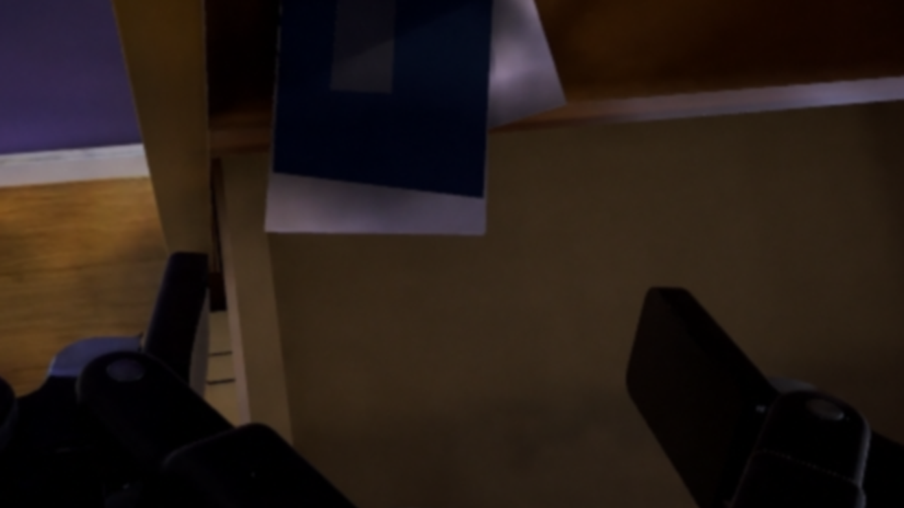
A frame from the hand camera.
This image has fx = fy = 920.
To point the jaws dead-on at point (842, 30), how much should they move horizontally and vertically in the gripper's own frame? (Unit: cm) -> Shift 13 cm to the right and 3 cm up.
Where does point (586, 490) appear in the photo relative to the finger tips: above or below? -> Point (586, 490) appears below the finger tips in the photo.
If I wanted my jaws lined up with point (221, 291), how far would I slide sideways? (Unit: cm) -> 5 cm to the left, approximately.
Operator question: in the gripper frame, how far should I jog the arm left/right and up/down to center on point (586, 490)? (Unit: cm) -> Aligning the claw with point (586, 490) in the gripper frame takes 8 cm to the right and 14 cm down.
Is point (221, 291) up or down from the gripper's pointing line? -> Shift down.
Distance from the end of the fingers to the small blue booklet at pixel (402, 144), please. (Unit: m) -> Approximately 0.06 m.
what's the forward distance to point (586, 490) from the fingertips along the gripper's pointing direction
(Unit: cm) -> About 11 cm.
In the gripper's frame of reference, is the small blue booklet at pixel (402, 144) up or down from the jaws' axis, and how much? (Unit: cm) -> It's 1 cm up in the gripper's frame.
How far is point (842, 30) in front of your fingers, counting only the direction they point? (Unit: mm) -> Looks like 90 mm.
